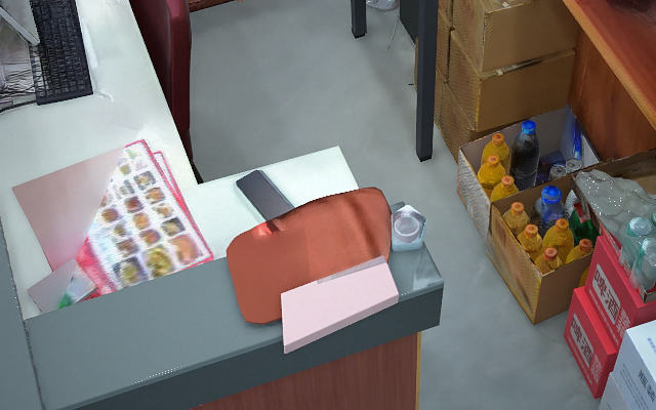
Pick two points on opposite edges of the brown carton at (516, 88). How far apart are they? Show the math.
Physical span: about 36.9 cm
Endpoints: (449, 78), (567, 97)
Apparent span = sqrt((567 - 449)^2 + (97 - 78)^2) = 120 px
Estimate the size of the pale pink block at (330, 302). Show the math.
Physical span: about 22.9 cm
Endpoints: (283, 324), (391, 274)
Apparent span = sqrt((391 - 283)^2 + (324 - 274)^2) = 119 px
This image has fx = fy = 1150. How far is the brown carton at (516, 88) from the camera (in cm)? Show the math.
Depth = focal length * physical span / apparent span = 1150 * 36.9 / 120 = 353.6 cm
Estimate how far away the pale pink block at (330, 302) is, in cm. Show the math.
Depth = focal length * physical span / apparent span = 1150 * 22.9 / 119 = 221.3 cm
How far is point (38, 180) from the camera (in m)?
2.796
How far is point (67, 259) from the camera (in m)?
2.649
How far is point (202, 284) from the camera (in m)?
2.251
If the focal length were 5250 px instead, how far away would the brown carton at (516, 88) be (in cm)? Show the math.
Depth = focal length * physical span / apparent span = 5250 * 36.9 / 120 = 1614.4 cm
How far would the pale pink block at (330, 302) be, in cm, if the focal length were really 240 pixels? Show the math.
Depth = focal length * physical span / apparent span = 240 * 22.9 / 119 = 46.2 cm
